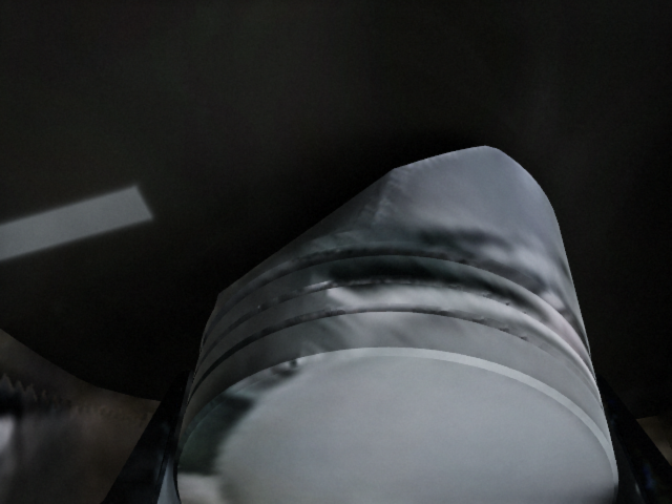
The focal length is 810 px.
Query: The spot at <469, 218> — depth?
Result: Approx. 11.6 cm.
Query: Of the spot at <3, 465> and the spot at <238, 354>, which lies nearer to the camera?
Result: The spot at <238, 354>.
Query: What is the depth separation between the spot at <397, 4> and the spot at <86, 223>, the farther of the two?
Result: Approx. 2.6 cm.
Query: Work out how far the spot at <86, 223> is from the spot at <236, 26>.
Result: Approx. 5.1 cm.
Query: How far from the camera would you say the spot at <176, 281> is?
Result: Approx. 16.5 cm.
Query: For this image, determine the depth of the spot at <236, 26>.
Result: Approx. 13.2 cm.
